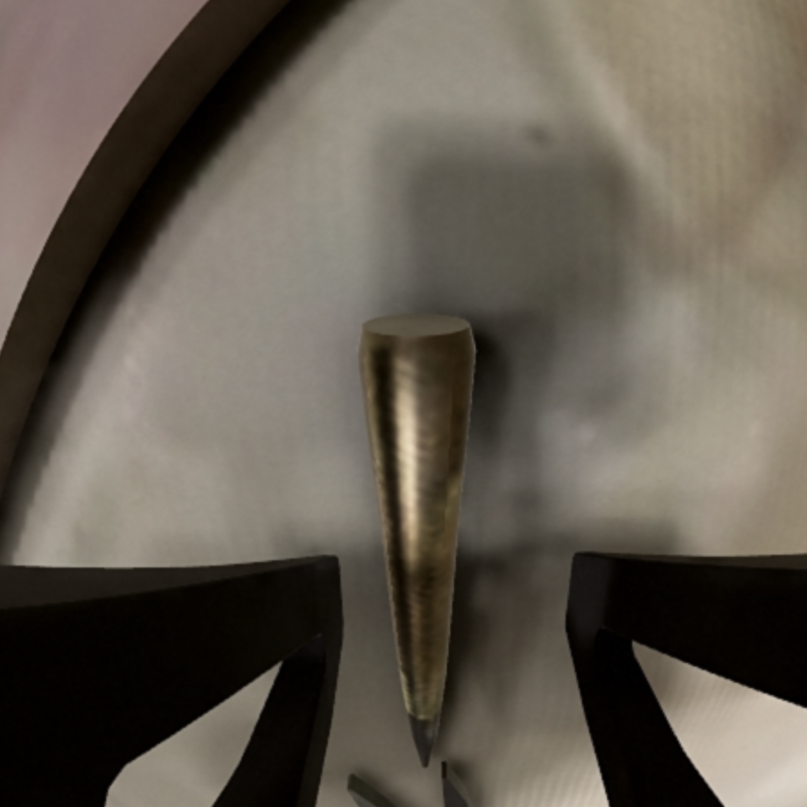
camera to the dark grey dividers at (361, 795) distance pls
Answer:
0.122 m
What's the left-right separation from the fingertips to the dark grey dividers at (361, 795)?
Answer:
Left by 0.025 m
From fingertips to the spot at pixel (251, 319), what's the distance?
Answer:
0.058 m
How far off are the gripper fingertips from the spot at pixel (692, 535)?
Answer:
0.058 m
Please tell me how far I should go up or down in the gripper's own frame to center on the dark grey dividers at (361, 795).
Answer:
Down by 0.094 m
